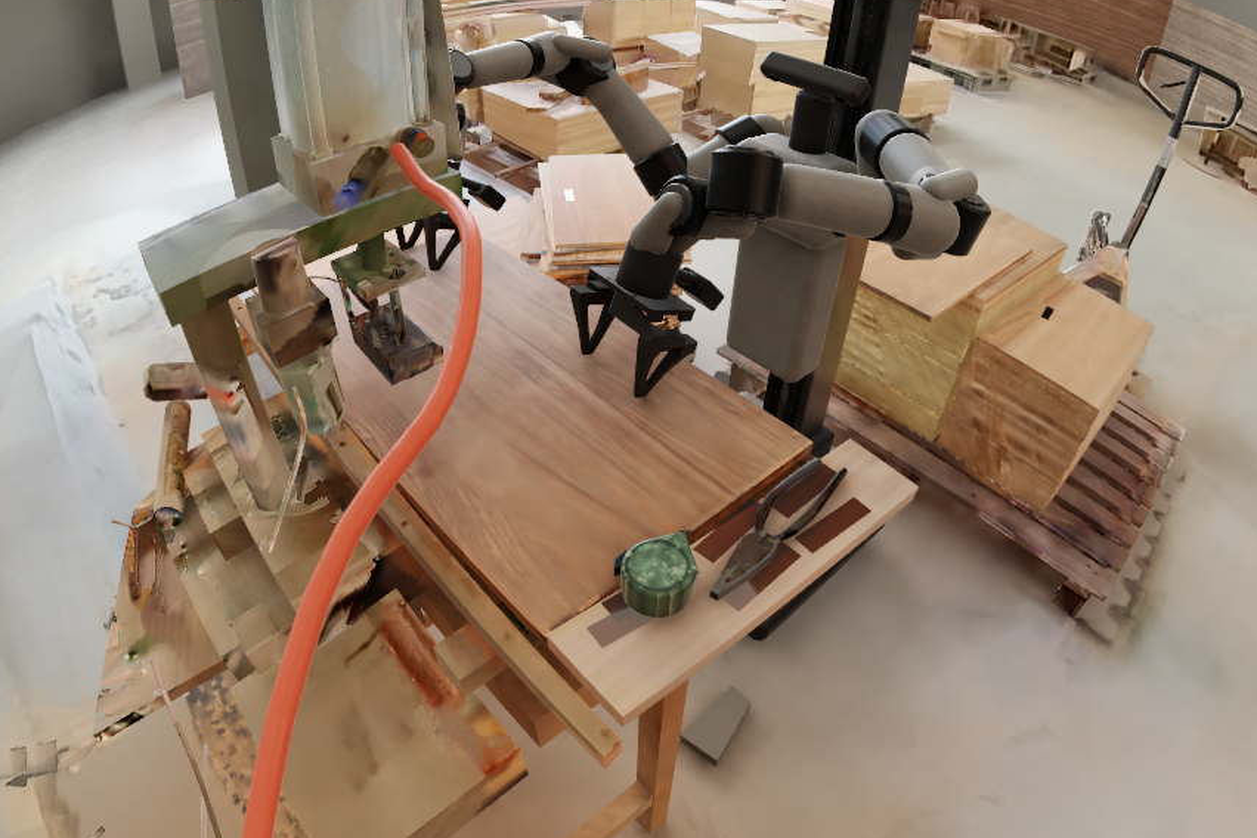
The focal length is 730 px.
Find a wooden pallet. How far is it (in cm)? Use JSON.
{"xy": [1149, 438], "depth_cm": 198.4}
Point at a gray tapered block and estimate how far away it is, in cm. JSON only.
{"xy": [725, 719], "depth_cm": 134.6}
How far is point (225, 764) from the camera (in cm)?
118.0
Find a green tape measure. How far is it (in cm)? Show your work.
Location: (646, 574)
Edges: (649, 539), (668, 616)
Size in the image = sqrt((668 - 649)**2 + (616 - 539)**2) = 79 px
True size ~ 6.1 cm
Distance = focal length * true size / size in the image = 730 * 6.1 / 79 = 56.4 cm
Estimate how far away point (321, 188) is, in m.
0.461
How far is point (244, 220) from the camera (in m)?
0.477
